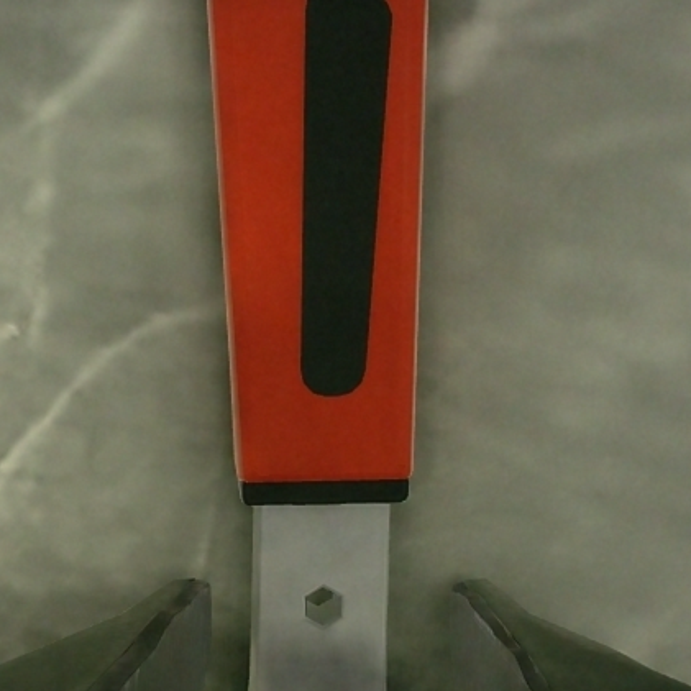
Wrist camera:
How far must the jaws travel forward to reach the level of the spot at (494, 471)? Reply in plain English.
Moving straight along its axis, the tool tip reaches the level of the spot at (494, 471) after 0.6 cm.
How big a vertical shift, in the gripper frame, aims the gripper at the spot at (494, 471)? Reply in plain English.
The up/down offset of the spot at (494, 471) from the tool axis, in the gripper's frame, is 3.3 cm up.
Give the horizontal offset in the image from the fingertips to the spot at (494, 471). Reply in plain English.
The left-right offset of the spot at (494, 471) with respect to the end effector is 2.9 cm to the right.
